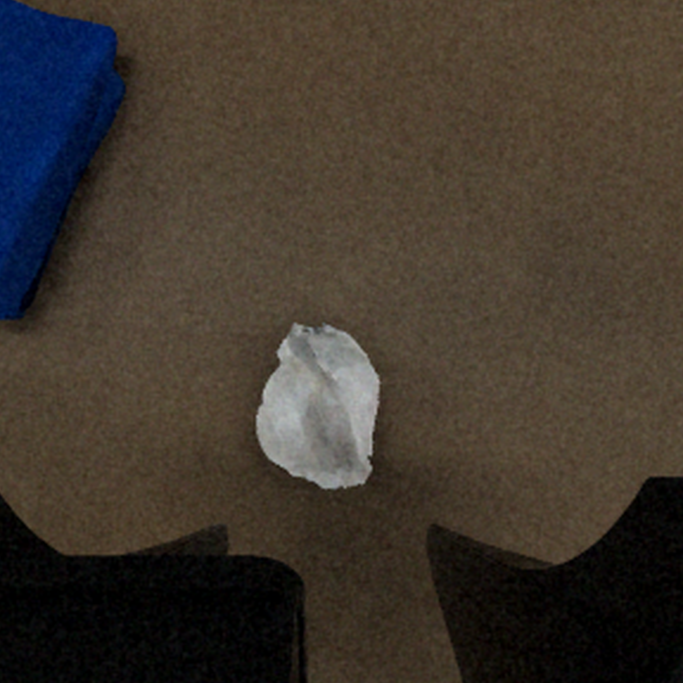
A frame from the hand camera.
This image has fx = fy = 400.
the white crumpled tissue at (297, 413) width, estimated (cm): 6.1
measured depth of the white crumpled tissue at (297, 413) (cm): 20.7
